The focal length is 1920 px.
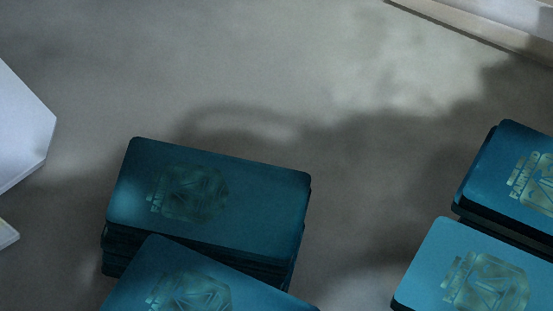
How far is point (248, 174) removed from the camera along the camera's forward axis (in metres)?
0.90

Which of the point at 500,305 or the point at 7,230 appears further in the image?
the point at 7,230

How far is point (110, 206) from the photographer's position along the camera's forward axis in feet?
2.90

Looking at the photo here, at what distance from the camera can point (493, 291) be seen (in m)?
0.82

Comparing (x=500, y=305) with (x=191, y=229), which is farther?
(x=191, y=229)

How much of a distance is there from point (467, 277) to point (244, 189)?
12.5cm

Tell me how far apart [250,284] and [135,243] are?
0.06m

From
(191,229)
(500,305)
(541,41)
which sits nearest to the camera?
(500,305)

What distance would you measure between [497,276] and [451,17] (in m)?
0.23

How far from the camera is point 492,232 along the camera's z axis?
2.820ft

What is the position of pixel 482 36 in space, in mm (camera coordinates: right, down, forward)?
(109, -63, 1011)

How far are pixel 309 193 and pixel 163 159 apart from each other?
71 millimetres

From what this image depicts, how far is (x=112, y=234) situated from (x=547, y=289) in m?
0.20

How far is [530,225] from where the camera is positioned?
0.84 meters

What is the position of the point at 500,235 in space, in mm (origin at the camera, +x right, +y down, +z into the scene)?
(100, 36, 859)

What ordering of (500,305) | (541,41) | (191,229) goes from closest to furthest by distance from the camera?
(500,305) → (191,229) → (541,41)

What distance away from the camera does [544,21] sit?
3.323 ft

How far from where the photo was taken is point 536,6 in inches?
40.10

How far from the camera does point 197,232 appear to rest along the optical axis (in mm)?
879

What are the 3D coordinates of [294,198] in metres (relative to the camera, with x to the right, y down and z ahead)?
(0.008, 0.020, 0.895)

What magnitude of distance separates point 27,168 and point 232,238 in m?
0.12

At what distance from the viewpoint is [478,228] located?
0.86 meters
